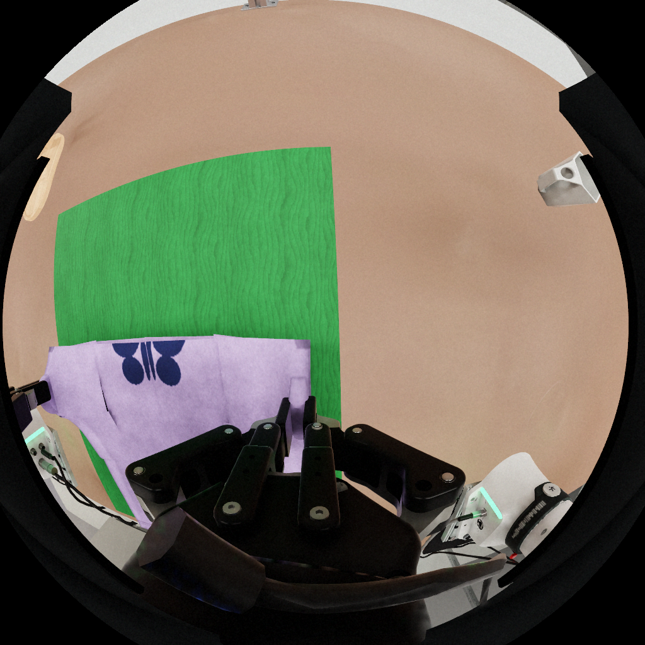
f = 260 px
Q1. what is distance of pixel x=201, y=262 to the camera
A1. 20.2 cm.

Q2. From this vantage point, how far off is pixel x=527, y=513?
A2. 21.2 cm.

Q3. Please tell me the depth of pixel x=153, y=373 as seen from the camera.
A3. 19.5 cm.

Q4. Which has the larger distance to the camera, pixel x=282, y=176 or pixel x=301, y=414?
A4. Pixel x=282, y=176.

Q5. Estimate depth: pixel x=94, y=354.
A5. 18.8 cm.

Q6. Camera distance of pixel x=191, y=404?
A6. 19.8 cm.

